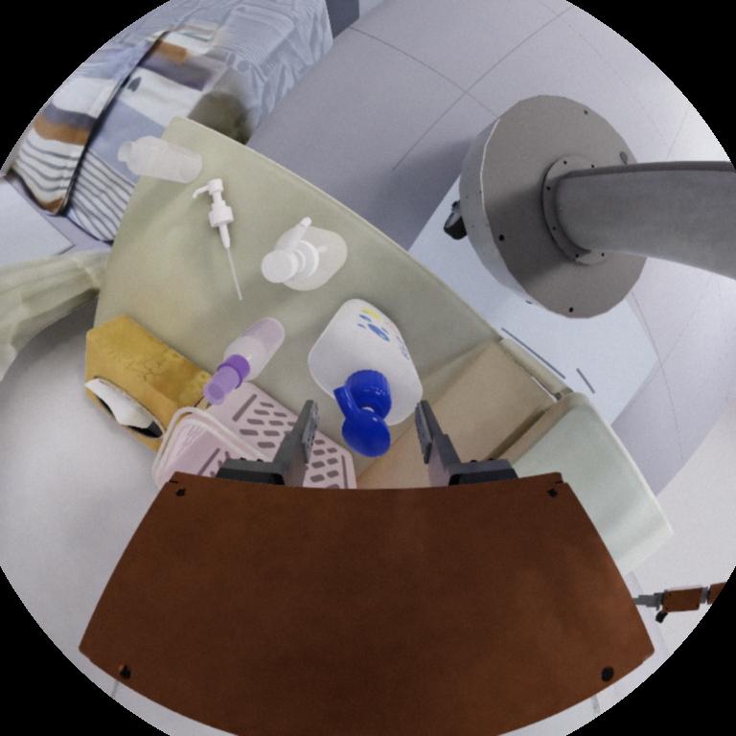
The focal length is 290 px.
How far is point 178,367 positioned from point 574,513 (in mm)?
390

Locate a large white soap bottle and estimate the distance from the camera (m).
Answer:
(368, 334), 0.196 m

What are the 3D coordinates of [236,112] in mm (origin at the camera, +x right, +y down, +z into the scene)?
(-237, -459, 333)

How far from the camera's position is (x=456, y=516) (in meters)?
0.080

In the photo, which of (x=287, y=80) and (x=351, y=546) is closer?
(x=351, y=546)

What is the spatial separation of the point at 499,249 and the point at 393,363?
45.2 cm

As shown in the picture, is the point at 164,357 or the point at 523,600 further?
the point at 164,357

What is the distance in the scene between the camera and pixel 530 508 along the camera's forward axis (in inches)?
3.09

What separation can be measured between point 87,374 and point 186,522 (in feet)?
1.202

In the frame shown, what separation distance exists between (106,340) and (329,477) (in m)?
0.321

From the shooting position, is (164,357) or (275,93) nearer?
(164,357)

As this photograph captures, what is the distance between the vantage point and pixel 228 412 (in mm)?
270

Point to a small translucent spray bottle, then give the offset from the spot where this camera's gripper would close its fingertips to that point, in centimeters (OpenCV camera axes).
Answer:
[251, 342], offset (-10.2, -4.9, 6.5)

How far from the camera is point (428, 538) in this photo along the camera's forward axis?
0.240 ft

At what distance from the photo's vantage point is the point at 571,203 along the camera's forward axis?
390 mm

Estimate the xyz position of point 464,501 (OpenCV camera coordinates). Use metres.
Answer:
(0.032, 0.044, 0.085)

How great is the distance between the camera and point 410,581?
0.061m

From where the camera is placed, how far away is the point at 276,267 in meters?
0.126

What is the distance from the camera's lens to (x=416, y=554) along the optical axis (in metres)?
0.068
